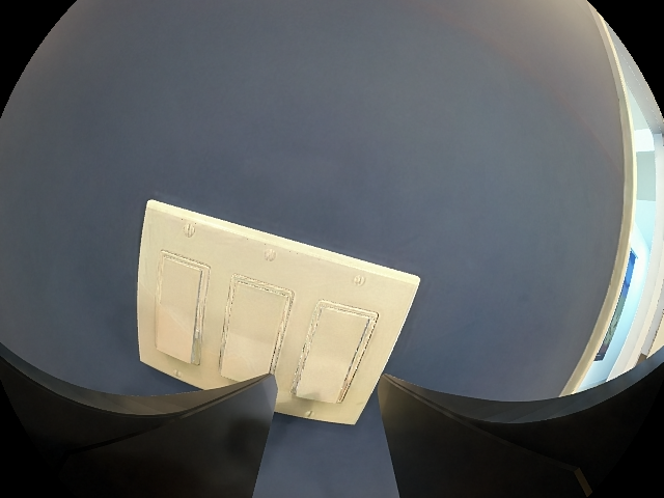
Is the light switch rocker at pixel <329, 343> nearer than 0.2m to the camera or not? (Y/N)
Y
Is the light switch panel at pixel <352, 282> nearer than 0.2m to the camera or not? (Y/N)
Y
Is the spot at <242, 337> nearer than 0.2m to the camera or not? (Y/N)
Y
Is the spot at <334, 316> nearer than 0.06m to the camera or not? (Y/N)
N
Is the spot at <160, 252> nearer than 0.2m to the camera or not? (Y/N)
Y
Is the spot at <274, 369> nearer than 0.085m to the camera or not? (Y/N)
N
